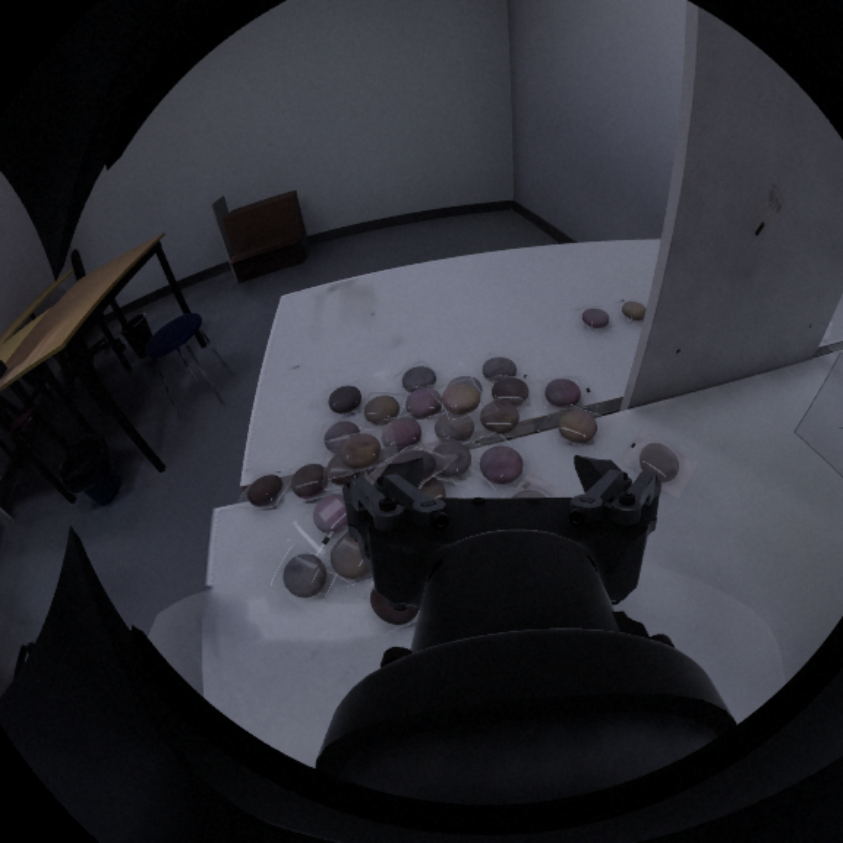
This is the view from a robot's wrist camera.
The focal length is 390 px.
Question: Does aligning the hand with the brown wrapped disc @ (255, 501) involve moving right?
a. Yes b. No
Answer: b

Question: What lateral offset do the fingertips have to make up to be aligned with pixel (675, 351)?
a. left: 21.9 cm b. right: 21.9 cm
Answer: b

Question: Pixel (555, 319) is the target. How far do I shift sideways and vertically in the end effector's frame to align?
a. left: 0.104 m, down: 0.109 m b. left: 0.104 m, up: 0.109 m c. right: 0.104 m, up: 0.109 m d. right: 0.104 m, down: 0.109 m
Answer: c

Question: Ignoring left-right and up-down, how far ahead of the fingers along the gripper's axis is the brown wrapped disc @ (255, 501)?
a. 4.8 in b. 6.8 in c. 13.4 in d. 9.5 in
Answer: a

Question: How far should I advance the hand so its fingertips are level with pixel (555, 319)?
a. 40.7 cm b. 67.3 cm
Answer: a

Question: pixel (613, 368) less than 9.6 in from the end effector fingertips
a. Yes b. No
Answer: b

